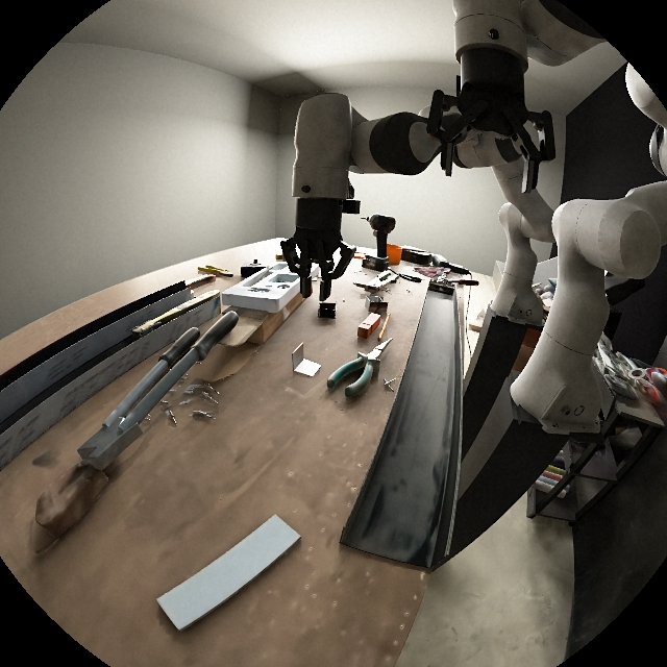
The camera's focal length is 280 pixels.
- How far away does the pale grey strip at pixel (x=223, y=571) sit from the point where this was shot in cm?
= 17.9
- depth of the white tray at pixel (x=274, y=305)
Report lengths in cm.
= 56.4
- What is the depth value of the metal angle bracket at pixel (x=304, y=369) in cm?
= 49.7
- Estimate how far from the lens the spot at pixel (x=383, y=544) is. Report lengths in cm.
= 22.4
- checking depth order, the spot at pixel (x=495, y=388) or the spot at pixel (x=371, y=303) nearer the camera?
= spot at pixel (x=371, y=303)
